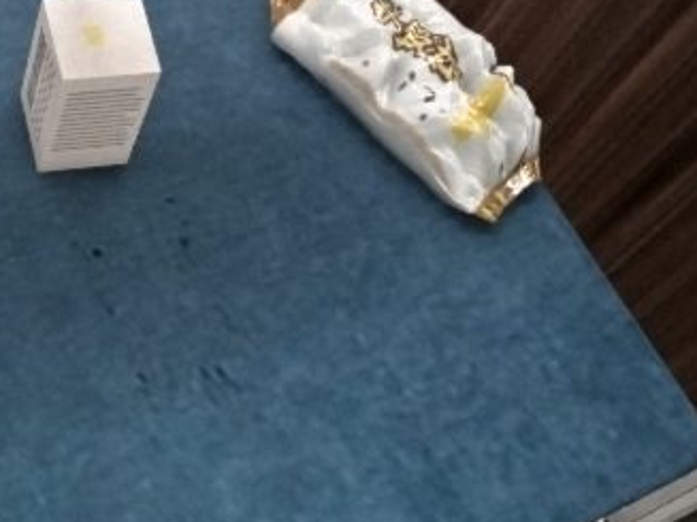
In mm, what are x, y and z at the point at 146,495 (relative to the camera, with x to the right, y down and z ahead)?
(-122, 142, 803)

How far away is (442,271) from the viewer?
37.46 inches

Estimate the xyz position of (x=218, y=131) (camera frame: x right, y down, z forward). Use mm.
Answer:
(-92, -91, 943)

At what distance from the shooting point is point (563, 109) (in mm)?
1362

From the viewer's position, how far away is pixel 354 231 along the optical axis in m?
0.943

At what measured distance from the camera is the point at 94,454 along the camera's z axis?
2.634 feet

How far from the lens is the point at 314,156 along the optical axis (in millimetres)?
960

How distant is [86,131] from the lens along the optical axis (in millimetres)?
849

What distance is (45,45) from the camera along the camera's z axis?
817mm

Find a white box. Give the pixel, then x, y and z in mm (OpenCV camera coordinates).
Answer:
[101,73], at (-149, -113, 799)

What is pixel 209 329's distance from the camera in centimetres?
86.9
